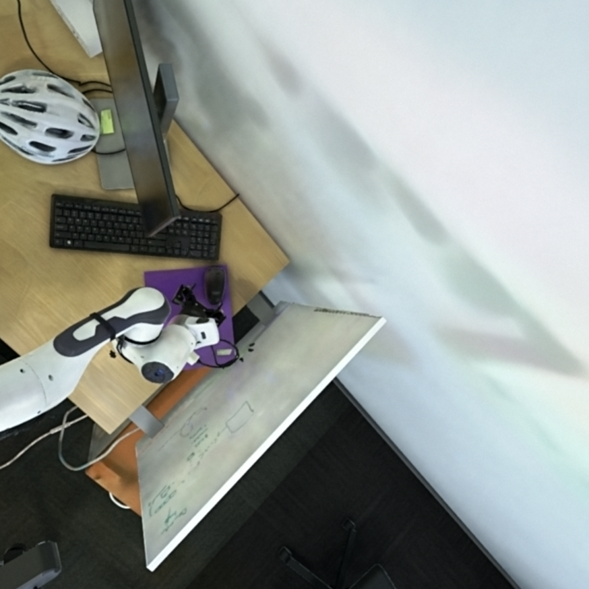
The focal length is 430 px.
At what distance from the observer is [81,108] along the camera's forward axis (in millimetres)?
1044

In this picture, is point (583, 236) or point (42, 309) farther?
point (42, 309)

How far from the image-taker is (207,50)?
33.26 inches

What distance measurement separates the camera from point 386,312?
1.138 meters

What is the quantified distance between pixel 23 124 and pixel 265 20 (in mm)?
666

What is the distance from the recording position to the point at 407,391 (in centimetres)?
150.6

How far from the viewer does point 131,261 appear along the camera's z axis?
1193 millimetres

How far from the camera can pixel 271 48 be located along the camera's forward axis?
0.701m

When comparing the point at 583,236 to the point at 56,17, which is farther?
the point at 56,17

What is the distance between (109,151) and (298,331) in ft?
2.311

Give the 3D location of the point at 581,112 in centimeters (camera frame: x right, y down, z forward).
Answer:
(27.7, -17.6, 43.6)

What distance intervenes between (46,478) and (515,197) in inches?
79.66

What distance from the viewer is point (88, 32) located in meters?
1.078

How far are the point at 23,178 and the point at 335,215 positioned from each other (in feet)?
2.642

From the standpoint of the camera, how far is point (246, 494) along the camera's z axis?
2136mm

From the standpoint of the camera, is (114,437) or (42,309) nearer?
(42,309)

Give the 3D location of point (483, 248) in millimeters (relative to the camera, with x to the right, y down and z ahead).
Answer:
(289, -71, 684)

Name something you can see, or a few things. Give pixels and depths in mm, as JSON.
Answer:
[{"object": "white bike helmet", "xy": [34, 100], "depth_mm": 978}, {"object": "black keyboard", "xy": [125, 230], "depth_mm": 1162}, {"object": "black computer monitor", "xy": [129, 103], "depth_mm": 848}]
